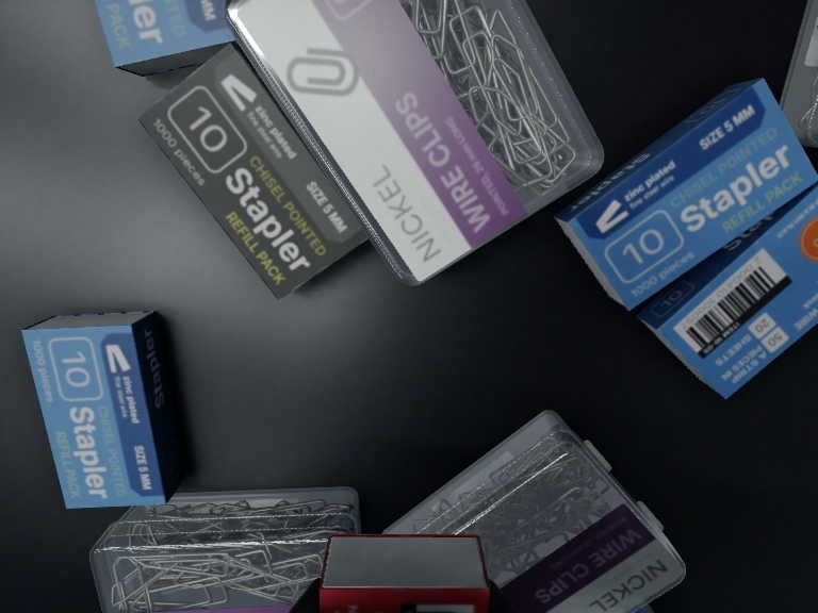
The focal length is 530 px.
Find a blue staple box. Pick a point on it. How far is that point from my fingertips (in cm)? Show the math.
Where the fingertips would meet: at (403, 605), depth ≈ 10.1 cm
Blue staple box: at (97, 384), depth ≈ 13.2 cm
Ahead = object depth - fingertip depth = 13.2 - 10.1 = 3.1 cm
Right of the fingertips ≈ -7.7 cm
Down from the fingertips ≈ -3.8 cm
Total distance = sqrt(ahead^2 + right^2 + down^2) = sqrt(3.1^2 + (-7.7)^2 + (-3.8)^2) = 9.1 cm
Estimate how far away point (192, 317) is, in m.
0.141
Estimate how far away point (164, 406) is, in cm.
14.2
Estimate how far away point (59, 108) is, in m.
0.127
